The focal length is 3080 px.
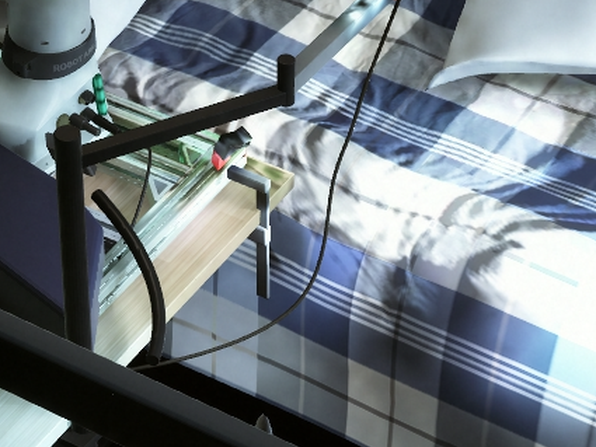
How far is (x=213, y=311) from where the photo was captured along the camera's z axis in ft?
14.398

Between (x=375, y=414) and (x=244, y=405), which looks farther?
(x=244, y=405)

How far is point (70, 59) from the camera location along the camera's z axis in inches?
160.86

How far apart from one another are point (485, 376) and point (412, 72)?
496 mm

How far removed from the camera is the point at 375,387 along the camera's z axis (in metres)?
4.269

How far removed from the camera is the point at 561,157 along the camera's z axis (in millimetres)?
4252

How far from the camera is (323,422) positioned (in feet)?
14.350

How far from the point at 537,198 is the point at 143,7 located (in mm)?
709

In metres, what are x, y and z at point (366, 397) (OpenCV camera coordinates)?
(0.096, 0.243, 4.292)

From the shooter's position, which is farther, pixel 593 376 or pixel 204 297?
pixel 204 297

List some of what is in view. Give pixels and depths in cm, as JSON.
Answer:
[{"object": "thick black cord", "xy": [119, 219], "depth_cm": 398.6}]

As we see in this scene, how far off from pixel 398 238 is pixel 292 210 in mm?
163

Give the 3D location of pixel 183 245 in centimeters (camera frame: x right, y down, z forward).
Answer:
(-15.2, 3.0, 407.6)

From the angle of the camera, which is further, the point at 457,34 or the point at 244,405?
the point at 244,405

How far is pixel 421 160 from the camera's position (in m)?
4.251

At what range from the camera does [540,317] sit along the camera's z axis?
4078 millimetres

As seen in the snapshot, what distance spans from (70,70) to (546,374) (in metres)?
0.751

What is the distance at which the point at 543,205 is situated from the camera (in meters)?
4.161
